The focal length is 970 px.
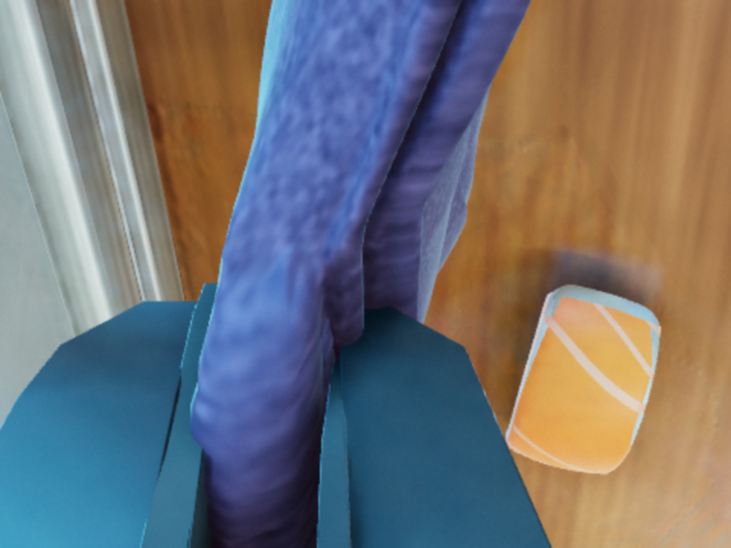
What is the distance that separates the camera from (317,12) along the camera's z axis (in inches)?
3.08

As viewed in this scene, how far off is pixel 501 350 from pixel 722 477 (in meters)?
0.070

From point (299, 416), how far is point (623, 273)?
17.2 cm

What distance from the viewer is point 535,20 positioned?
0.202 metres

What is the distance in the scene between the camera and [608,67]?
20.4 centimetres

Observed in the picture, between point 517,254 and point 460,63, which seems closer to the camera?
point 460,63

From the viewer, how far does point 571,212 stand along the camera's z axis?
0.226 metres

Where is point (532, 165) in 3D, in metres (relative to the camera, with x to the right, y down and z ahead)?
(0.038, -0.025, 0.222)

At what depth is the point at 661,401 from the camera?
252 millimetres

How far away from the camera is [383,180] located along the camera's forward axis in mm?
76

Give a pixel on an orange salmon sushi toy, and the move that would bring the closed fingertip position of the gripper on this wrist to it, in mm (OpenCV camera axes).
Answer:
[549,425], offset (51, 24, 132)

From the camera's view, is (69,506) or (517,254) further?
(517,254)

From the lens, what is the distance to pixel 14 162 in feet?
0.661

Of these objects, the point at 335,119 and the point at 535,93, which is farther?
the point at 535,93

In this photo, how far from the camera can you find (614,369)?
21.8 cm

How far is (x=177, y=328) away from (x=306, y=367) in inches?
0.57

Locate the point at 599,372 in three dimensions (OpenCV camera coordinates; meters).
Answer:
(0.052, 0.022, 0.218)
